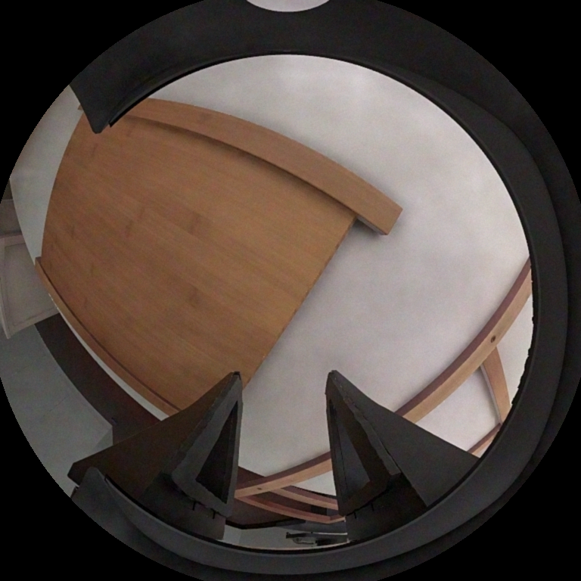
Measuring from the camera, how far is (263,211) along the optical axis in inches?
3.91

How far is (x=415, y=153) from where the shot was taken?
3.54 inches

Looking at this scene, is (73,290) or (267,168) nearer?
(267,168)

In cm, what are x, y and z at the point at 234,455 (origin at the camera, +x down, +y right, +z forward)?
(6.8, -2.3, 6.5)

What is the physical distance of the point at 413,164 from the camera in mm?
92

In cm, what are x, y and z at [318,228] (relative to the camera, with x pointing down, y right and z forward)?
(-3.1, 1.4, 10.0)

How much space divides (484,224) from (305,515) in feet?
1.43

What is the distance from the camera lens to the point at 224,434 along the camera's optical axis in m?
0.07

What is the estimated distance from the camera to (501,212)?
90mm

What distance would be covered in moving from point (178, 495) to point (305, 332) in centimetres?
10.3

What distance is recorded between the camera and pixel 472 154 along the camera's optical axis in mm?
83

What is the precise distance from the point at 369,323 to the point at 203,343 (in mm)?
102

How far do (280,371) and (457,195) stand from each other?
0.536 ft

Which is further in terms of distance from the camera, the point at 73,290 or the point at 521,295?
the point at 73,290

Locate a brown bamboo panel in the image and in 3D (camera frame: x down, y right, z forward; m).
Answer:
(197, 265), at (-0.014, -0.052, 0.108)

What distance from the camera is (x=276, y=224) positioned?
0.330ft

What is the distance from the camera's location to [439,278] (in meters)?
0.11

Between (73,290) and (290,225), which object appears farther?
(73,290)
